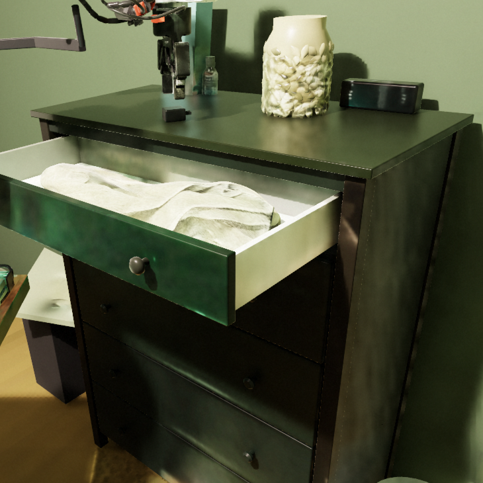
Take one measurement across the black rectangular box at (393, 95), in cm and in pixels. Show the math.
Physical size ≈ 16.0 cm
Endpoints: (340, 90), (422, 99)
Size in pixels = √((422 - 340)² + (99 - 90)²) = 82 px
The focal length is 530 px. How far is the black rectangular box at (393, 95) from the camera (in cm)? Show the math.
Depth = focal length × physical size / size in pixels = 530 × 16.0 / 82 = 103.4 cm
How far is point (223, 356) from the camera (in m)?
1.177
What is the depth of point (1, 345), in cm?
241.3
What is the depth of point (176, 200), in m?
0.901
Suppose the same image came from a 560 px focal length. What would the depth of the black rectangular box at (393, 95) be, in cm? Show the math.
Depth = focal length × physical size / size in pixels = 560 × 16.0 / 82 = 109.3 cm
